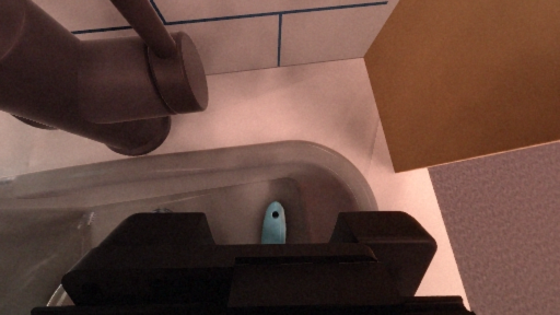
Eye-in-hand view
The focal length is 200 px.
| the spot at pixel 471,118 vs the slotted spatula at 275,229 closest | spot at pixel 471,118 |
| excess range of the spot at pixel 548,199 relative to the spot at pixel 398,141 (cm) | 66 |
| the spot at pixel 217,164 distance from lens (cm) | 10 |
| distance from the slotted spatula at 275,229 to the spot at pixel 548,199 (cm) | 123 |
